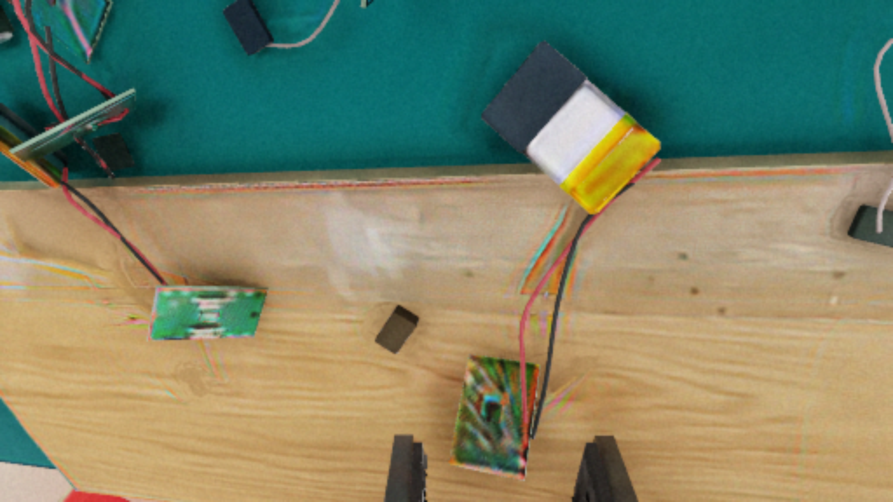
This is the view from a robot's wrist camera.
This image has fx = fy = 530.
Counting only the direction the gripper points, the small dark block is ahead of the jaw tips by 3 cm.
Counting only the direction the gripper points, the circuit board seen at (49,140) is ahead of the jaw tips by 4 cm.
Counting only the direction the gripper points, the electronic component seen at (555,138) is ahead of the jaw tips by 3 cm.
